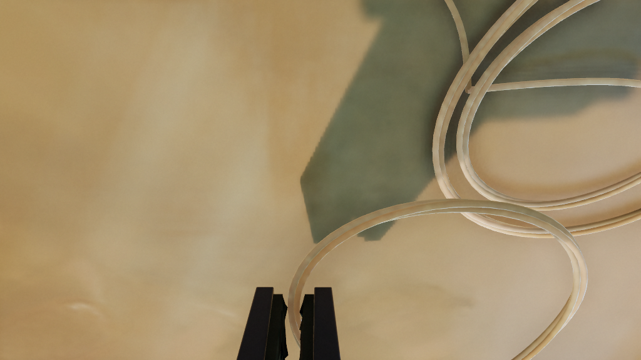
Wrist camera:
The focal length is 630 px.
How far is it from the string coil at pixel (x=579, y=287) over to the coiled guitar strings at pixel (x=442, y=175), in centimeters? 3.8 cm
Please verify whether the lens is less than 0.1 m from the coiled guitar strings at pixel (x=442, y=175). nope
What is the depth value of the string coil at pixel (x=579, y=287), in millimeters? 132 mm
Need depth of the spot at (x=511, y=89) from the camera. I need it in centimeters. 12.9 cm
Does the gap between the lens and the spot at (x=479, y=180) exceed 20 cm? nope
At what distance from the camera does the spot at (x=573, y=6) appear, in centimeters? 11.7 cm
